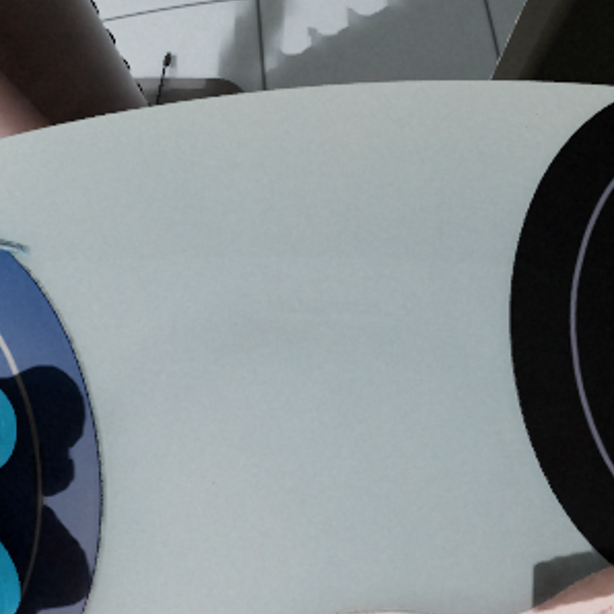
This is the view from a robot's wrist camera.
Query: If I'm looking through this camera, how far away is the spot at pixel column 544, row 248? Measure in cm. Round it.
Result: 29
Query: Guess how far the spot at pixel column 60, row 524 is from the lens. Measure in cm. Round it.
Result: 27
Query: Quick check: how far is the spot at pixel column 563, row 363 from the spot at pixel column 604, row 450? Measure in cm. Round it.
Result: 5
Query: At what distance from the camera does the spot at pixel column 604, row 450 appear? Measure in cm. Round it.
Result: 27
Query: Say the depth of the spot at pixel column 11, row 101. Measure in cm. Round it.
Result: 52
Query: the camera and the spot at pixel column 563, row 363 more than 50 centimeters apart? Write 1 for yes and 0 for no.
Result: 0
